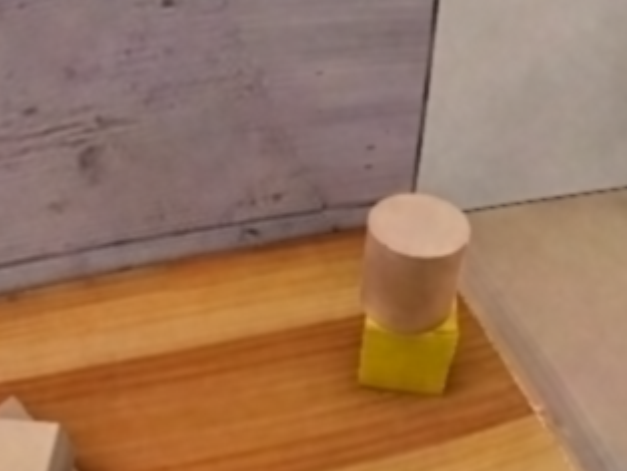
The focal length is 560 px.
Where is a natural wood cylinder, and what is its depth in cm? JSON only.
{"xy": [401, 229], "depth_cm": 14.5}
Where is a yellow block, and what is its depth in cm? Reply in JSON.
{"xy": [391, 359], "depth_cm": 16.8}
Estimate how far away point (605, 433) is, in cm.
16.5
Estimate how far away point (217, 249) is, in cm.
22.6
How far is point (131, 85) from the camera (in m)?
0.169
